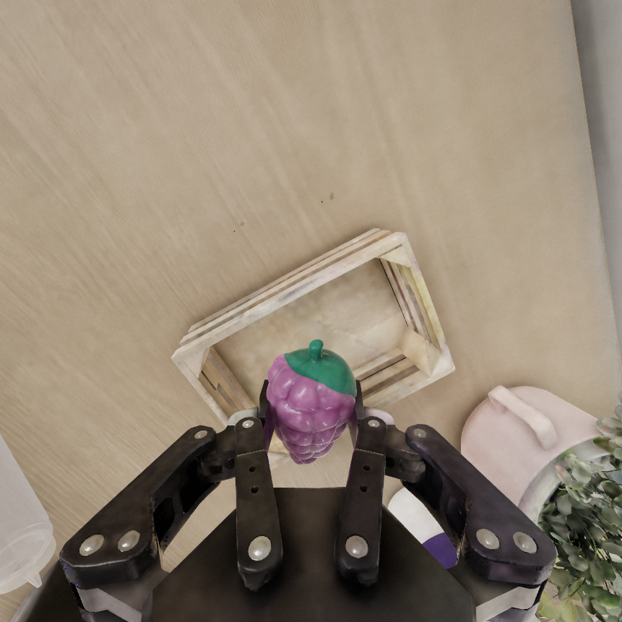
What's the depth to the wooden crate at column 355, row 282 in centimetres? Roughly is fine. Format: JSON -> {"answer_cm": 25}
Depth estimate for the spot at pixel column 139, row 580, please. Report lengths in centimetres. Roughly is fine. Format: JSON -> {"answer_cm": 8}
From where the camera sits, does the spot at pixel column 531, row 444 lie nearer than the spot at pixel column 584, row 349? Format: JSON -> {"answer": true}
